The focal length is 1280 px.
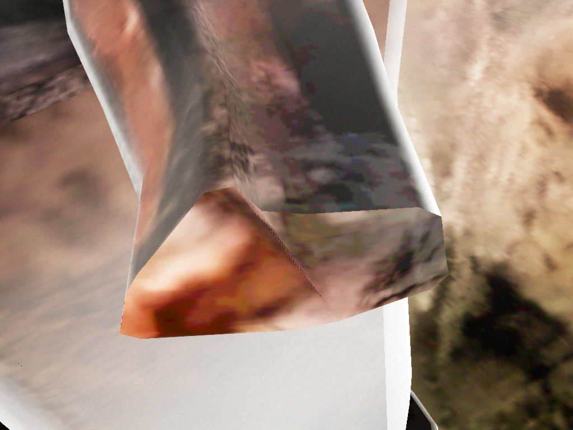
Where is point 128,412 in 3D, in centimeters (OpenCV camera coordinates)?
(-8.9, 11.2, 72.2)

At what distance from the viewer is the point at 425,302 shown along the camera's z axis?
1.505 metres

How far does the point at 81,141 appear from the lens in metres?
0.510

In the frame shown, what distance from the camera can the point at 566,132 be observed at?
5.755 ft

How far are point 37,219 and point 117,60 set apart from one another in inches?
5.99

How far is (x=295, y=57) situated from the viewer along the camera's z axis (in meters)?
0.356

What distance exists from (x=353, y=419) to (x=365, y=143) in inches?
29.22

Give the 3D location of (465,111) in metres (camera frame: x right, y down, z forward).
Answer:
(0.249, -0.144, 1.775)

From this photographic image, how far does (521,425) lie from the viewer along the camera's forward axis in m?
1.376

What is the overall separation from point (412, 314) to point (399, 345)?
1.673ft

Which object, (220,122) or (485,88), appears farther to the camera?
(485,88)

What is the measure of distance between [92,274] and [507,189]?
45.79 inches

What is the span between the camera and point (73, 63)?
46.5 centimetres

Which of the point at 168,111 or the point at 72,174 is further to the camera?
the point at 72,174

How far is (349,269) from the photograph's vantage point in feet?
1.080

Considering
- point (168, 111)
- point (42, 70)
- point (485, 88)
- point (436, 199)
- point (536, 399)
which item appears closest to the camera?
point (168, 111)

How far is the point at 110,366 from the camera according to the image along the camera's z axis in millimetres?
655
